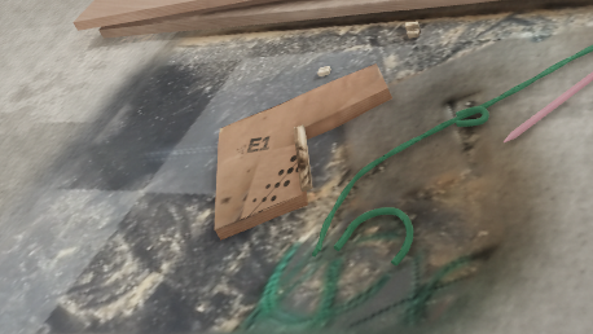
the pink pointed stick @ column 557, row 102 camera range	105.4 cm
point column 175, row 31 camera range	160.0 cm
point column 360, row 71 camera range	125.0 cm
point column 254, row 192 camera range	113.0 cm
point column 281, row 166 camera range	115.1 cm
point column 350, row 100 camera range	120.2 cm
